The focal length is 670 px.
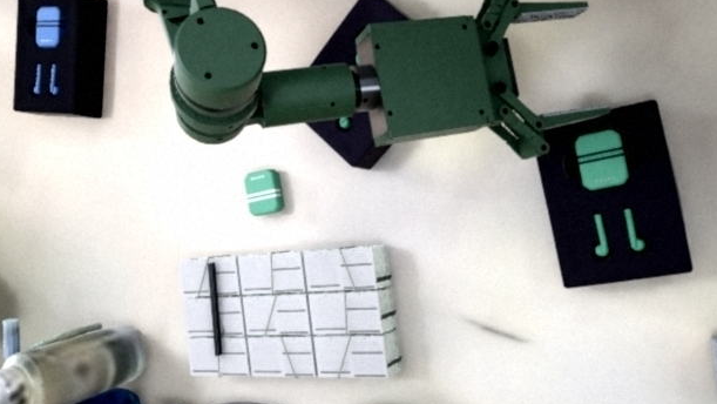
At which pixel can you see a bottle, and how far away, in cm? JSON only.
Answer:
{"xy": [70, 364], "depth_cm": 80.2}

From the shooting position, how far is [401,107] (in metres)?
0.524

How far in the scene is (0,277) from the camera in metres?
1.027

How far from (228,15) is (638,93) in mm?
443

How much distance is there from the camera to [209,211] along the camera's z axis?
87.2 centimetres

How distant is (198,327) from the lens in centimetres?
82.9

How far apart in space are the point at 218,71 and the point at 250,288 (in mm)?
440

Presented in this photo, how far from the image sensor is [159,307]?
2.984 ft

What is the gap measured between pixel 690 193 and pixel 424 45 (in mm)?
318

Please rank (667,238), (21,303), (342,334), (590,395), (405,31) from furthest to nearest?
1. (21,303)
2. (342,334)
3. (590,395)
4. (667,238)
5. (405,31)

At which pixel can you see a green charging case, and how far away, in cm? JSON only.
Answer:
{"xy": [257, 182], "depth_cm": 81.8}

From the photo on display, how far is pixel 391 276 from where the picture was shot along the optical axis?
0.773 meters

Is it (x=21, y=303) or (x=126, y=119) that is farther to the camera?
(x=21, y=303)

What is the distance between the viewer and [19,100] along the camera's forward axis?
93.5cm

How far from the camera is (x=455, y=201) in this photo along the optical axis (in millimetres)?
742

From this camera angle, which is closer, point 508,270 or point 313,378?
point 508,270

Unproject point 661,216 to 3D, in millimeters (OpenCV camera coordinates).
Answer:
(282, 14, 618)

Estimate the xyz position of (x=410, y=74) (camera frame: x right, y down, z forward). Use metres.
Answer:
(0.041, -0.101, 0.529)

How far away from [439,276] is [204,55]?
1.424 feet
